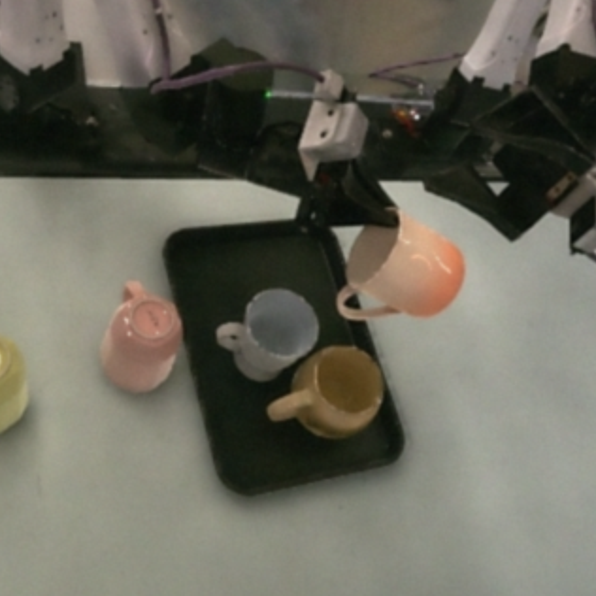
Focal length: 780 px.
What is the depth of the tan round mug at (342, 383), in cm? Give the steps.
True size ≈ 11.0 cm
Endpoints: (307, 428), (366, 354)
Size in pixels = sqrt((366 - 307)^2 + (428 - 354)^2) = 95 px
Depth = focal length * true size / size in pixels = 780 * 11.0 / 95 = 90.3 cm
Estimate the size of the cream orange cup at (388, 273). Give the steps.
True size ≈ 11.5 cm
Endpoints: (351, 251), (446, 307)
Size in pixels = sqrt((446 - 351)^2 + (307 - 251)^2) = 110 px
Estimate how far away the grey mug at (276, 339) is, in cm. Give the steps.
True size ≈ 8.2 cm
Endpoints: (249, 304), (293, 361)
Size in pixels = sqrt((293 - 249)^2 + (361 - 304)^2) = 72 px
Depth = focal length * true size / size in pixels = 780 * 8.2 / 72 = 88.8 cm
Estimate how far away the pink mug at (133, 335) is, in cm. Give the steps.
True size ≈ 7.6 cm
Endpoints: (109, 326), (176, 353)
Size in pixels = sqrt((176 - 109)^2 + (353 - 326)^2) = 72 px
Depth = focal length * true size / size in pixels = 780 * 7.6 / 72 = 82.3 cm
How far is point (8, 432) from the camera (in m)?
0.831
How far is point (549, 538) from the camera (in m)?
0.968
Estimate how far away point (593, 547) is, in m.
0.980
